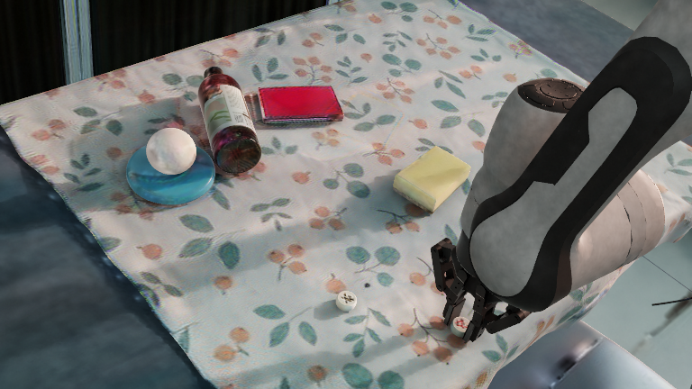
Operator: Tell me: the dark red bottle @ (214, 100) or the point at (225, 9), which is nearer the camera?
Robot: The dark red bottle @ (214, 100)
Operator: how far away is the dark red bottle @ (214, 100) from the white ball @ (167, 145)
Robot: 125 mm
Operator: Is the yellow sponge @ (426, 175) in front of the point at (243, 37), as seen from the camera? Reply YES or NO.
Robot: YES
Operator: The point at (399, 31) — depth?
Robot: 1399 mm
Operator: Estimate the distance from the camera to the white ball @ (167, 145).
Robot: 980 mm
Operator: What's the as-the-crow-flies distance from the point at (179, 359) to the yellow sponge @ (426, 175)?
Robot: 429 mm
Operator: Need the closer of the point at (195, 323) and the point at (549, 113) to the camera.
Robot: The point at (549, 113)
Operator: How far is the point at (179, 359) from where the picture was taken?
Robot: 834 mm
